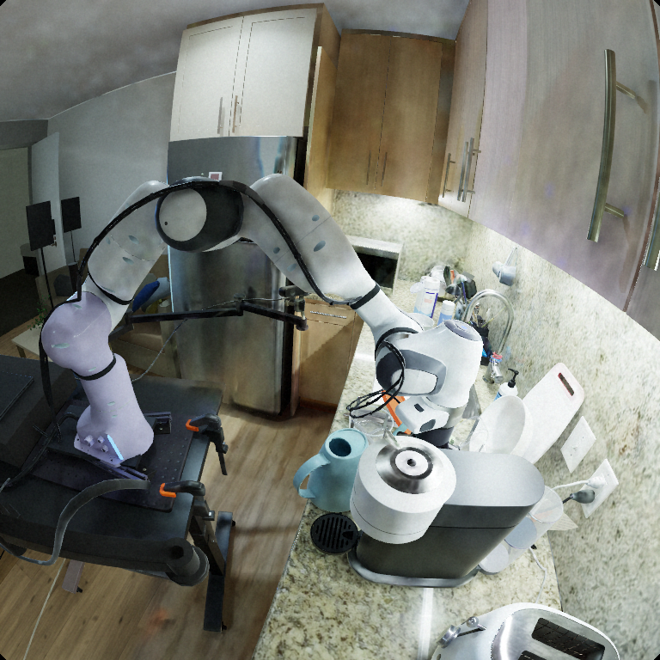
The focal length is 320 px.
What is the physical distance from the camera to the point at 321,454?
1.955 feet

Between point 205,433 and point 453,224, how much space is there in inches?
76.67

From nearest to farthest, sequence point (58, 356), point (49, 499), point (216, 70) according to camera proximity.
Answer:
1. point (58, 356)
2. point (49, 499)
3. point (216, 70)

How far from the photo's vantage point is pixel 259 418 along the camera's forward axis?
206.3 centimetres

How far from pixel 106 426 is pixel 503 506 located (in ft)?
2.451

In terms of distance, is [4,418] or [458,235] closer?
[4,418]

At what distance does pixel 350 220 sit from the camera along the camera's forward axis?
211.7cm

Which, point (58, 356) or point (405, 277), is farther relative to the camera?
point (405, 277)

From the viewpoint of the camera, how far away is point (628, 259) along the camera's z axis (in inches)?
7.86

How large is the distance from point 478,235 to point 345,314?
3.192ft

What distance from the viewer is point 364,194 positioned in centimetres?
201.8

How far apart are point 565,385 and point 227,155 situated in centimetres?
160.1

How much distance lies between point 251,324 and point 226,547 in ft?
3.718

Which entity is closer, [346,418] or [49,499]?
[49,499]

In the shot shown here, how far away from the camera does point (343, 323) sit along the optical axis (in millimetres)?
1812

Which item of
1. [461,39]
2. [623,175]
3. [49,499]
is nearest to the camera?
[623,175]

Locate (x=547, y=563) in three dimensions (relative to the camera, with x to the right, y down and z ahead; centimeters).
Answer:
(49.7, 53.3, 46.6)

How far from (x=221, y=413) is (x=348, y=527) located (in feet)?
5.653

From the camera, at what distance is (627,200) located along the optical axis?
0.638 feet

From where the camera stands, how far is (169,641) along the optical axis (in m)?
0.725

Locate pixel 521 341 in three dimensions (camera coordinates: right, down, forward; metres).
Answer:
(0.690, 0.042, 1.008)

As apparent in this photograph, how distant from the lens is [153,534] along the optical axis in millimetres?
485

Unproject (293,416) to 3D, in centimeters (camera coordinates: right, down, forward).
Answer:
(-25.1, 59.3, 212.6)
